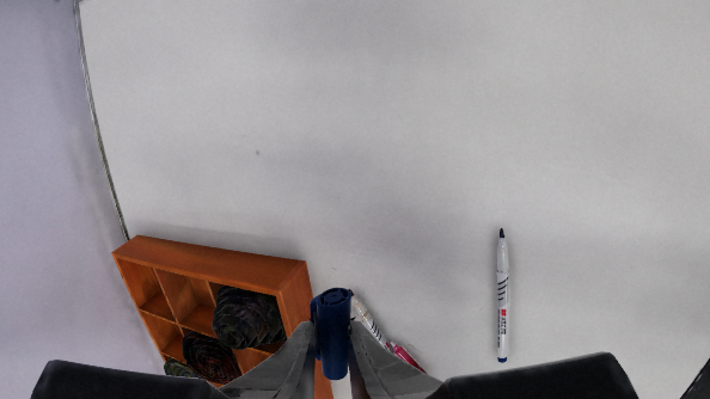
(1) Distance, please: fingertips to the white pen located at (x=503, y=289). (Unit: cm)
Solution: 18.7 cm
